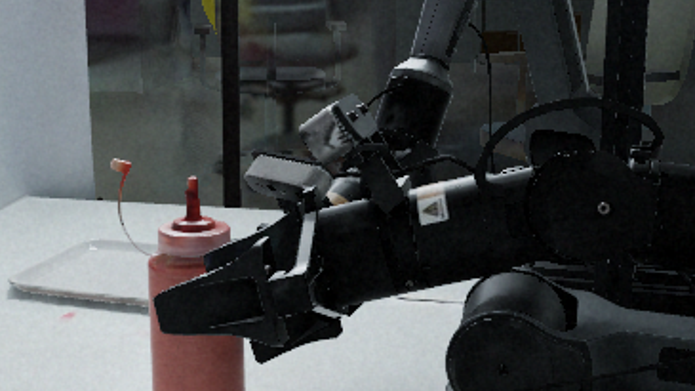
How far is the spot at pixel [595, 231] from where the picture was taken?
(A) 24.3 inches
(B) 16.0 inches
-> A
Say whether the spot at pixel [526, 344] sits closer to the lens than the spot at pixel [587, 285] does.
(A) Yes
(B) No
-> A
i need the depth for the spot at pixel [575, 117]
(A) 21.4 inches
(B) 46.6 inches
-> B
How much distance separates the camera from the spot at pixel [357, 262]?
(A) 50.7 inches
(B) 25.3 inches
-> B
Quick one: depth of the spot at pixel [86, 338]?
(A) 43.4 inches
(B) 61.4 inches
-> A
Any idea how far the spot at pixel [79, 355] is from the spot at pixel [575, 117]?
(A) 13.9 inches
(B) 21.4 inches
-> B
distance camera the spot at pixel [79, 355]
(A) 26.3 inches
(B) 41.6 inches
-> B
